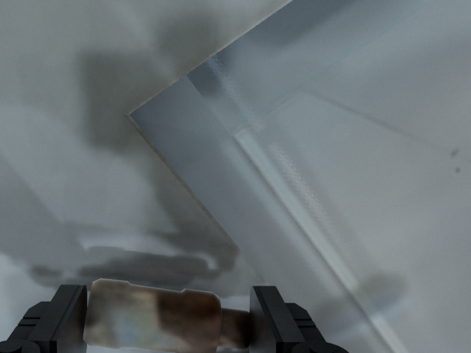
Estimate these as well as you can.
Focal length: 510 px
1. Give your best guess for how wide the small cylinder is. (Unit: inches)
roughly 0.7 in
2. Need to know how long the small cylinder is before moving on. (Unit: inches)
roughly 1.8 in
